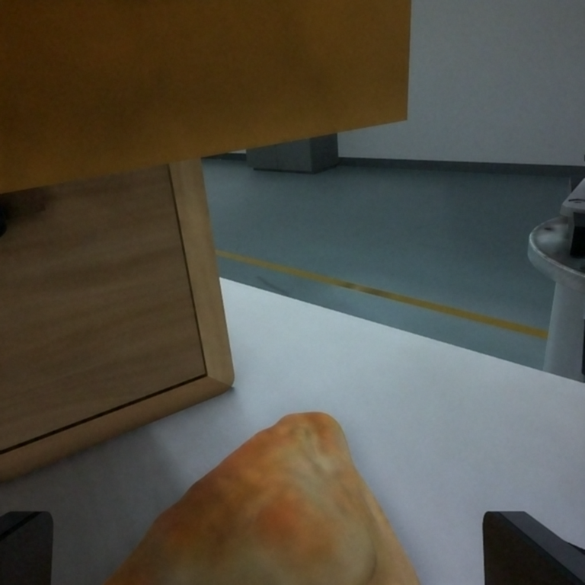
end effector tip to pixel (x=257, y=402) distance (centimetres)	16
Up/down to aim the fingers at pixel (x=551, y=249) (camera frame)	up
approach-axis distance from the jaw tips to pixel (x=447, y=438) (centimetres)	12
pixel (x=447, y=438) sideways distance from gripper (centimetres; positive means left)	-8
